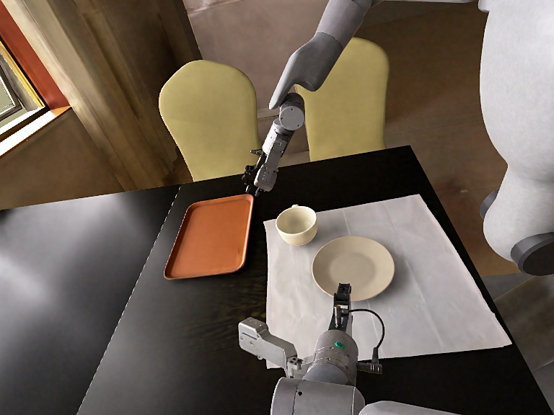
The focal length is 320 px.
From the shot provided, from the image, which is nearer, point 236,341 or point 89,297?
point 236,341

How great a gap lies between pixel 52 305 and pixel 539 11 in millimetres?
1119

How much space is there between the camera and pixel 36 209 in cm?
124.9

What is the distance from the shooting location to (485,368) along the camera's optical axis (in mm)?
512

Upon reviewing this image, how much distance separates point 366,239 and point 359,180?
261mm

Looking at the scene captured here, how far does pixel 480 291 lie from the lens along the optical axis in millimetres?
609

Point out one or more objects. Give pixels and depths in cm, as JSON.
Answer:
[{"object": "orange tray", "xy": [222, 229], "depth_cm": 91.7}, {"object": "white cup", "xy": [293, 228], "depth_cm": 83.2}, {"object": "plate", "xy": [350, 253], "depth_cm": 73.7}]

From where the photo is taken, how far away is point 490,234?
0.600 metres

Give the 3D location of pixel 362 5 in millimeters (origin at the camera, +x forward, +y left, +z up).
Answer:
(687, -185, 438)

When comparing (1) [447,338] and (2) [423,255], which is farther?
(2) [423,255]

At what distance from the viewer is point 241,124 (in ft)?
4.908

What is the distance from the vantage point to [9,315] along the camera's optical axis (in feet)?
2.779

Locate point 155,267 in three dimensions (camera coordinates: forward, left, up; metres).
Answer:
(0.866, 0.332, -0.165)

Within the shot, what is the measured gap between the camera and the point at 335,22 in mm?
681

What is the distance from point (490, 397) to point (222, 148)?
1.359 meters

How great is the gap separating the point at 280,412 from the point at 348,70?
144.8cm

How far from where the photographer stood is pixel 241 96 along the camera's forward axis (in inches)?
56.38

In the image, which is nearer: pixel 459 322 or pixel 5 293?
pixel 459 322
